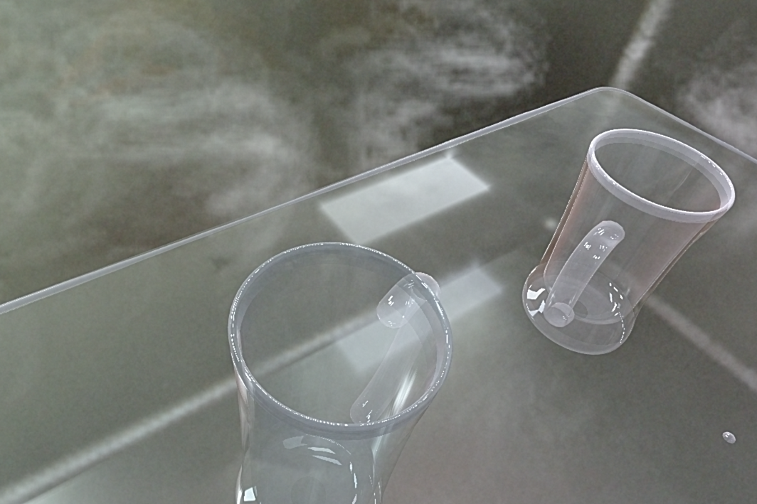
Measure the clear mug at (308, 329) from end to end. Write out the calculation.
Actual size ≈ 7.3 cm
Edges: (241, 284), (427, 408)
Apparent size = √((427 − 241)² + (408 − 284)²) = 224 px
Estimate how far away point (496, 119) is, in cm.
32.8
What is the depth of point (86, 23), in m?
0.166
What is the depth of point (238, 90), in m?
0.211
